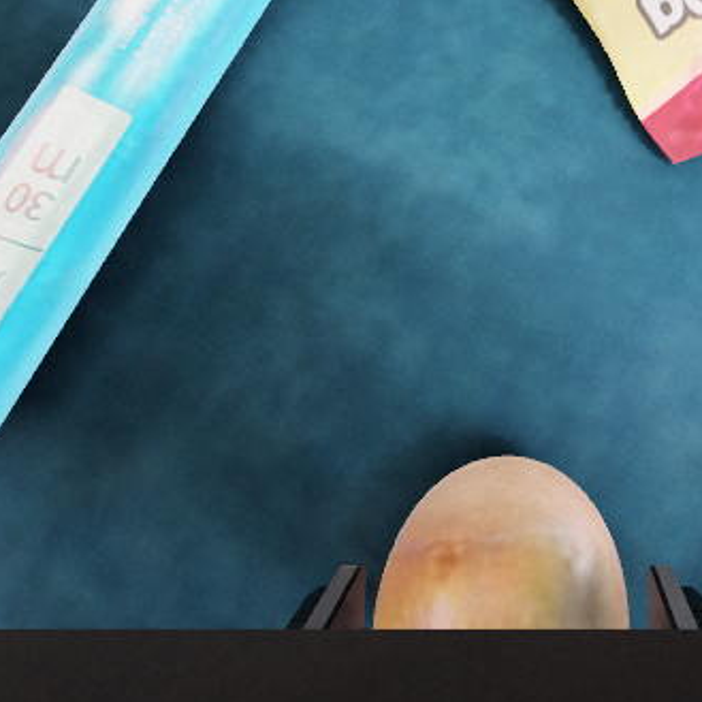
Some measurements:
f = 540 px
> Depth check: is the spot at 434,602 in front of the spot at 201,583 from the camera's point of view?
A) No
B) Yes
B
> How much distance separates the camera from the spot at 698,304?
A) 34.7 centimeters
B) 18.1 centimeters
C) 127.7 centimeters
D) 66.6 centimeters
B
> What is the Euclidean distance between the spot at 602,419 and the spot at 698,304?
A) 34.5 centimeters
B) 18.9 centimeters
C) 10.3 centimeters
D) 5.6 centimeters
D
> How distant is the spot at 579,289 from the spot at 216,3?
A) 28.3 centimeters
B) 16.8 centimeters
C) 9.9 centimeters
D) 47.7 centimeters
B
